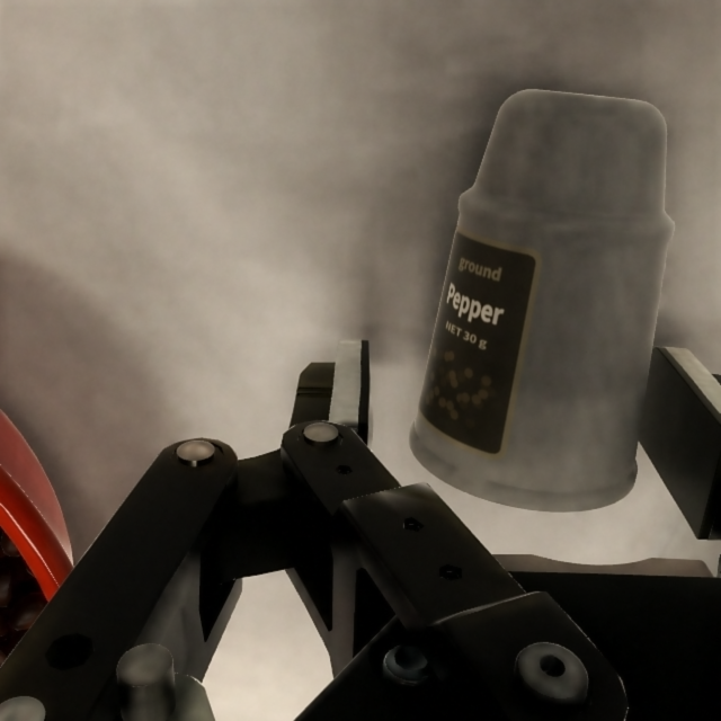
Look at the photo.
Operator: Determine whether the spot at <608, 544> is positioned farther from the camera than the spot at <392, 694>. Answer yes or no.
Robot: yes
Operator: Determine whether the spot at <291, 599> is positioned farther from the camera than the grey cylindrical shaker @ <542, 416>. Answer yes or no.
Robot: yes
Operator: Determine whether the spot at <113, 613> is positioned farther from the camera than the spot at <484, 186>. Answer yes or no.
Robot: no
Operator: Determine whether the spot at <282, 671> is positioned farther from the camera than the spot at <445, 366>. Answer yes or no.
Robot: yes
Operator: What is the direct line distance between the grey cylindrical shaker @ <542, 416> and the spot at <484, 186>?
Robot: about 4.1 cm
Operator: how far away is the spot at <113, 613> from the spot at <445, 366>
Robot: about 7.8 cm
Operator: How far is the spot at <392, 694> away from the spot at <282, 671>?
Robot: about 15.1 cm
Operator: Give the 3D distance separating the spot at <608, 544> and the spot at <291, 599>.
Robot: about 8.3 cm
